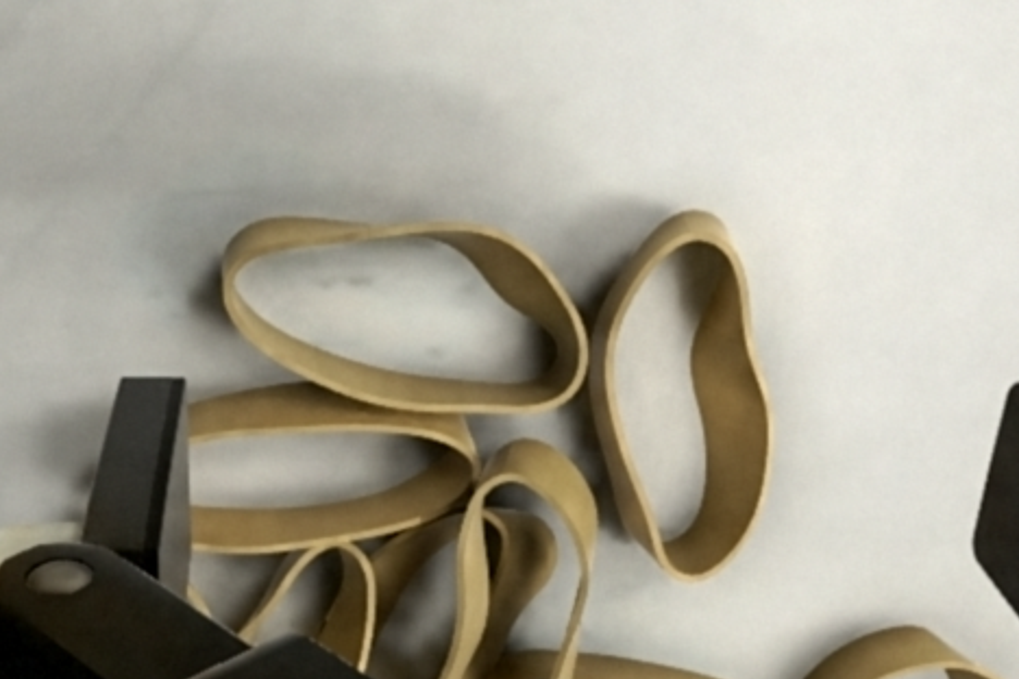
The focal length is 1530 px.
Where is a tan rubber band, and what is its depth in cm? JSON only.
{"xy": [399, 390], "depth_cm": 21.7}
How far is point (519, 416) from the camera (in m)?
0.226
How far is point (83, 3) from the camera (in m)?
0.195
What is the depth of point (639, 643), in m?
0.245
